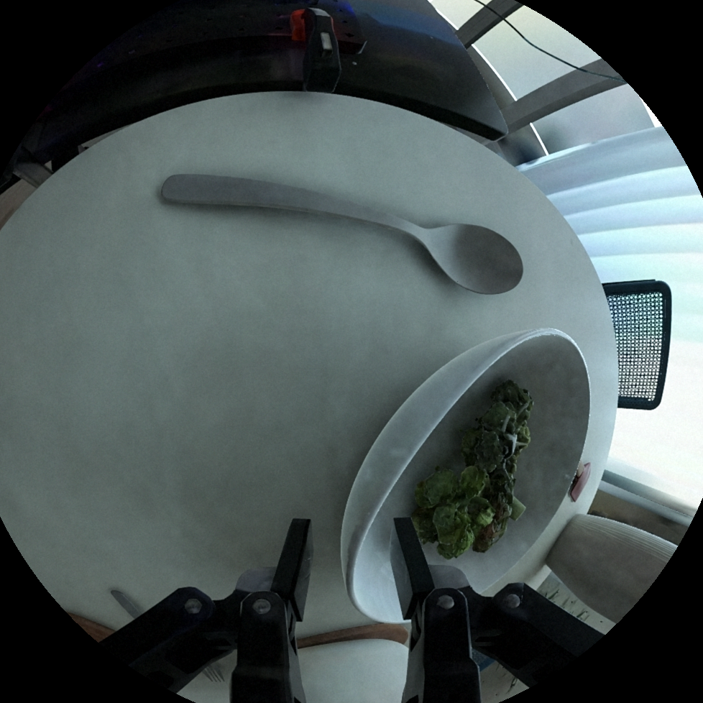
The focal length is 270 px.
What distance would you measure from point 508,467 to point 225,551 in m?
0.162

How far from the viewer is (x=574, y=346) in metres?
0.101

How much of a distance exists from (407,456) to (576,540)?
0.542m

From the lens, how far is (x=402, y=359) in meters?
0.130

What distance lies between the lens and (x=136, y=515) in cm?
8.9

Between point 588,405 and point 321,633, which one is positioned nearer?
point 588,405

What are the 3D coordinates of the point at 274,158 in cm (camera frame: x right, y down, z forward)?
(-3.5, -8.9, 9.6)

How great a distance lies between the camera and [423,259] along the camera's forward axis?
12.8cm

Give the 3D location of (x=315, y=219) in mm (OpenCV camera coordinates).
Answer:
(-16, -58, 107)

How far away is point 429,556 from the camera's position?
0.137m

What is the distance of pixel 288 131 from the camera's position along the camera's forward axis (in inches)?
3.77

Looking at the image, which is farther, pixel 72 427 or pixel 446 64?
pixel 446 64

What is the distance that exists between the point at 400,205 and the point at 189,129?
11.5 cm

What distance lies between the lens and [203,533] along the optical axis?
0.104m

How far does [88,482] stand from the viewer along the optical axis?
0.256ft

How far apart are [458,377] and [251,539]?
13.4 centimetres

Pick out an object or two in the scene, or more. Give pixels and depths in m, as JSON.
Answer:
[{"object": "silver spoon", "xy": [469, 247], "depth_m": 0.133}, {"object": "chair", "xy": [628, 403], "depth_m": 0.553}, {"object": "green vegetable", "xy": [494, 441], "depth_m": 0.101}, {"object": "green broccoli", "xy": [459, 534], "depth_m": 0.106}, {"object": "vase", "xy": [566, 550], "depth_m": 0.275}]

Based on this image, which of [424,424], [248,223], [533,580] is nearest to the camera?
[424,424]
